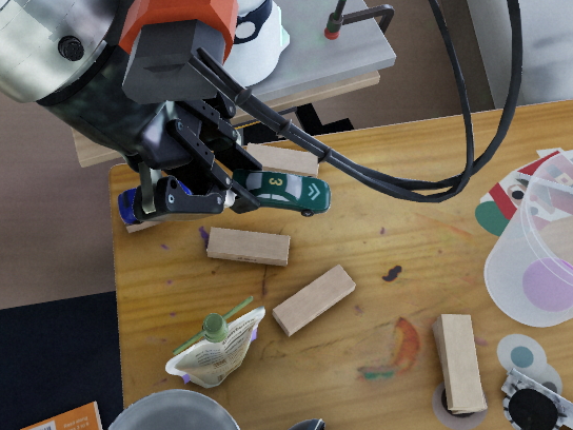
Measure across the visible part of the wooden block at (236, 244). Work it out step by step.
True size ≈ 7.5 cm
Endpoints: (208, 241), (288, 251)
Apparent size = √((288 - 208)² + (251 - 241)²) = 81 px
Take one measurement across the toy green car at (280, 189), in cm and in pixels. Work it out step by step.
True size ≈ 2.7 cm
Endpoints: (278, 208), (283, 173)
Apparent size = √((283 - 278)² + (208 - 173)²) = 35 px
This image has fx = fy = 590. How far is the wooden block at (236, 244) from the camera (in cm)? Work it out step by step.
Distance = focal length · true size / apparent size = 590 · 7.5 / 81 = 54.6 cm
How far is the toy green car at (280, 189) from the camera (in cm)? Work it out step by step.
Distance = focal length · true size / apparent size = 590 · 2.7 / 35 = 45.5 cm
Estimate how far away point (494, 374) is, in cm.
51.1
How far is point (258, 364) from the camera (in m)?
0.51
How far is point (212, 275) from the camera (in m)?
0.55
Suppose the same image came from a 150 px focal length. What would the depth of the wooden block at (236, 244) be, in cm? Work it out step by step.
Distance = focal length · true size / apparent size = 150 · 7.5 / 81 = 13.9 cm
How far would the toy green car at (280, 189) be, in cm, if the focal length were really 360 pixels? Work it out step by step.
Distance = focal length · true size / apparent size = 360 · 2.7 / 35 = 27.8 cm
